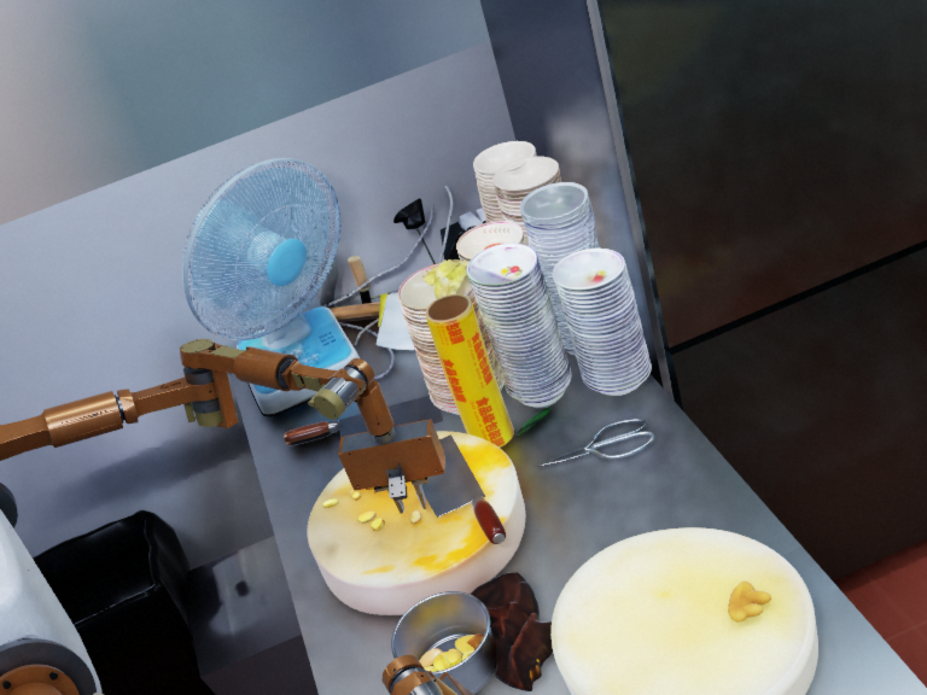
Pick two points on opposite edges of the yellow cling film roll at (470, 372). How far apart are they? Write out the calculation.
Physical span: about 8.5 cm
Opposite edges: (446, 380), (491, 366)
Span in the image = sqrt((491 - 446)^2 + (380 - 366)^2) = 47 px
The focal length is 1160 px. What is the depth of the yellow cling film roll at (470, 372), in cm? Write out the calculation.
Depth = focal length * physical span / span in the image = 1160 * 8.5 / 47 = 209.8 cm
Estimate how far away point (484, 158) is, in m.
2.439
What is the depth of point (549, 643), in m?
1.762
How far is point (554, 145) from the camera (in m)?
2.356
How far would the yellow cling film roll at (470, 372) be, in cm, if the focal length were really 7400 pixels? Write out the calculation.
Depth = focal length * physical span / span in the image = 7400 * 8.5 / 47 = 1338.3 cm
